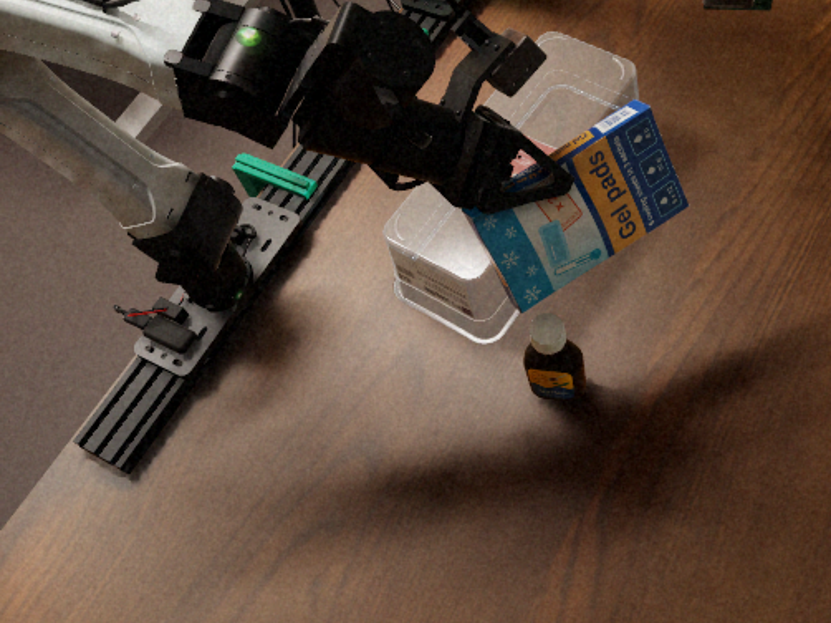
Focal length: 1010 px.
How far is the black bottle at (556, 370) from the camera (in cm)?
90.6
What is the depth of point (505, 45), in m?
0.720
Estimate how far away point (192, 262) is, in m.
0.889
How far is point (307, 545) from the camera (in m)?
0.884
